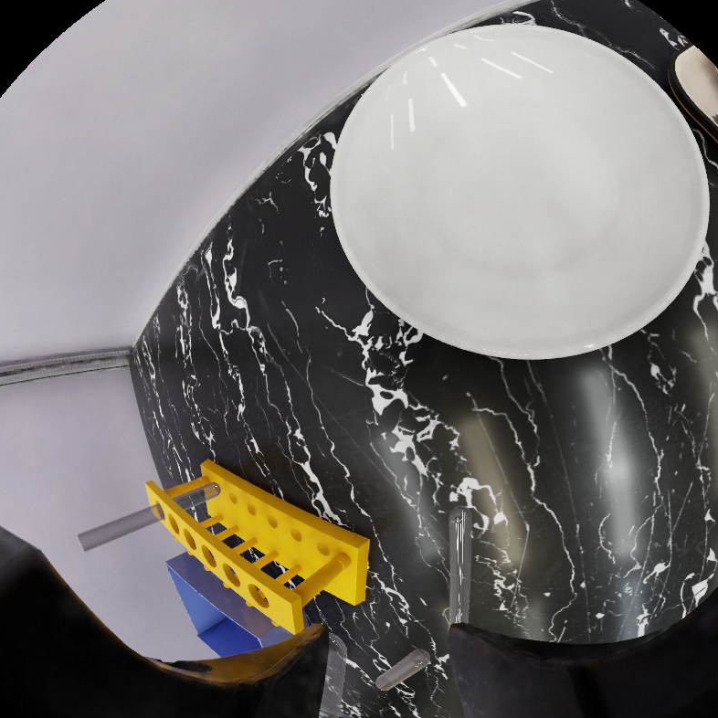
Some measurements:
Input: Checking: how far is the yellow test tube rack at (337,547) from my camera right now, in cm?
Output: 23.7 cm
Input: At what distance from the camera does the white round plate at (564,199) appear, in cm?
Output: 14.2 cm
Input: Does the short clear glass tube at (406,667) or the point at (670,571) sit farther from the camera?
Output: The short clear glass tube at (406,667)
